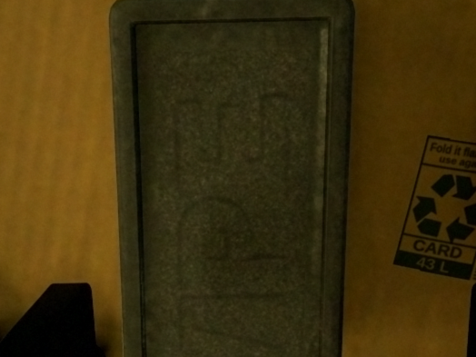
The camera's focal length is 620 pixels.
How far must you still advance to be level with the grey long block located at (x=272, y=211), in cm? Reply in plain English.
In the gripper's forward direction, the gap from the tips to the grey long block located at (x=272, y=211) measures 2.0cm.
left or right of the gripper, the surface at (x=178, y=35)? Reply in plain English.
To bring the tool in line with the surface at (x=178, y=35), nudge it left.
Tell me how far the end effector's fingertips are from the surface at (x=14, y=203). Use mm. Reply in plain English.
Distance from the claw tips to the surface at (x=14, y=203) is estimated at 139mm.
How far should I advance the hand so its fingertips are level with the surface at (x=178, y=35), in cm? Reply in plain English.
For the fingertips to be even with the surface at (x=178, y=35), the arm must advance 1.9cm.
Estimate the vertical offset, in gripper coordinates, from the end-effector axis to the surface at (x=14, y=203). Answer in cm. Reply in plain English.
The gripper's vertical error to the surface at (x=14, y=203), expressed in its own frame, is 1.2cm down.
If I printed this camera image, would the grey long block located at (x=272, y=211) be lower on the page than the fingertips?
No.
